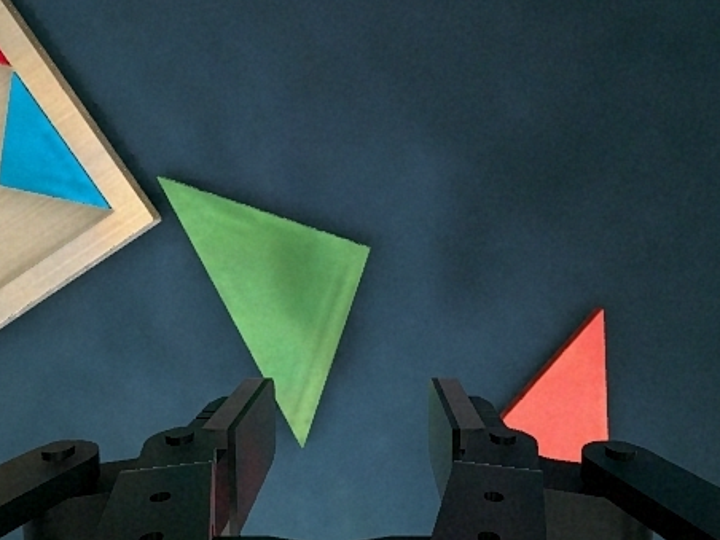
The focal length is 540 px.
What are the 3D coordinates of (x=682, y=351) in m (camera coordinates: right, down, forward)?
(0.110, 0.028, 0.180)

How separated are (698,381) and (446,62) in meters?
0.14

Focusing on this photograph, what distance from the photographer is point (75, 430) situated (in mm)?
184

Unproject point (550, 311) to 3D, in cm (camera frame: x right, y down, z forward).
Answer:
(6.4, 1.4, 17.9)

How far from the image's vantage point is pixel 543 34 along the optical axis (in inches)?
6.67

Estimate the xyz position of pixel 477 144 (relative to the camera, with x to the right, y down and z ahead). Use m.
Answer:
(0.038, -0.041, 0.173)

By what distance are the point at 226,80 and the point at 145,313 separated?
8.0cm

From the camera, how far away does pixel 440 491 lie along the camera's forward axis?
118mm

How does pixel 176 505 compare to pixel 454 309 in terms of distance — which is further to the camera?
pixel 454 309

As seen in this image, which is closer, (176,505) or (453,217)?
(176,505)

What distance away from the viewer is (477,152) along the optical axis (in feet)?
0.57

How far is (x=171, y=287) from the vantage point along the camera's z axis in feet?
0.59

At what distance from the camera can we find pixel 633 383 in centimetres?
18.1

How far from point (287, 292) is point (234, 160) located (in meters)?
0.05

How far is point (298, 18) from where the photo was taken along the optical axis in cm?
17.0

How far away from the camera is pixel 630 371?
0.18 m

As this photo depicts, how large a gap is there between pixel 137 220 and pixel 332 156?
0.06 m

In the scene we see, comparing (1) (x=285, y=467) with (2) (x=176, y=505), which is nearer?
(2) (x=176, y=505)

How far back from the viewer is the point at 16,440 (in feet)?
0.61

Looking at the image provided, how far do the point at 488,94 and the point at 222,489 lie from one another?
137 mm

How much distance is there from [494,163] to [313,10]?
0.07 meters
